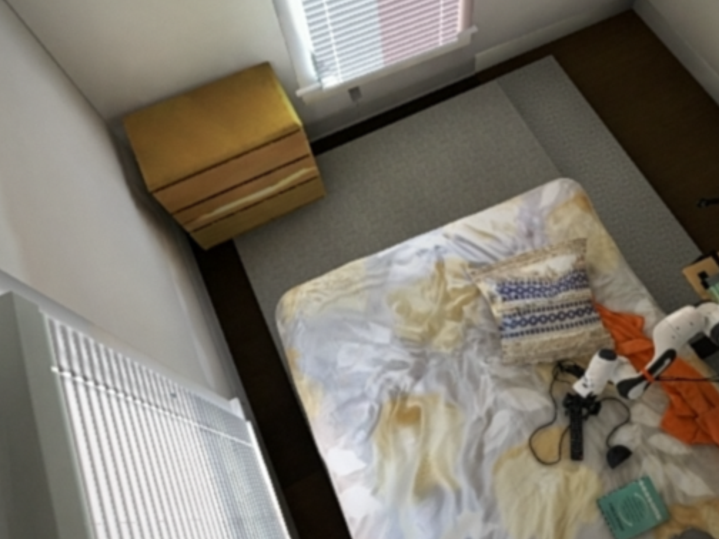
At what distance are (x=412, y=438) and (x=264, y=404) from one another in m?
1.122

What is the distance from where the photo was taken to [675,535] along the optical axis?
204.5 cm

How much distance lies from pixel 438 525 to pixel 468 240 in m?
1.209

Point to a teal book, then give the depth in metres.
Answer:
(631, 499), 2.105 metres

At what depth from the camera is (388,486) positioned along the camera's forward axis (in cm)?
224.0

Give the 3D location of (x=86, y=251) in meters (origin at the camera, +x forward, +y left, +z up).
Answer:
(1.963, 0.884, 0.061)

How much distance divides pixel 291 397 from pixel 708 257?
2206mm

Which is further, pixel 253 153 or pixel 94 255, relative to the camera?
pixel 253 153

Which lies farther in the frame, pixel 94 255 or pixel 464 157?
pixel 464 157

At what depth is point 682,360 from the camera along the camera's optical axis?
88.61 inches

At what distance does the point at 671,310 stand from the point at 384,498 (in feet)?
6.389

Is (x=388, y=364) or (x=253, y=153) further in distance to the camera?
(x=253, y=153)

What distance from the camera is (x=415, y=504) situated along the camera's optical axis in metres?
2.233

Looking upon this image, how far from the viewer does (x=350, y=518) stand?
226.3 cm

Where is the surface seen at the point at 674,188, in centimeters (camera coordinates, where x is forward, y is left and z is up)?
(327.4, -194.3, 49.7)

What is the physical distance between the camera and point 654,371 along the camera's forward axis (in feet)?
6.492

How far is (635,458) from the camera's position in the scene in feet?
7.122

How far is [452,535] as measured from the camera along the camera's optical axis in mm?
2152

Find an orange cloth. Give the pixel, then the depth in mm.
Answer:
(714, 419), 2124 mm
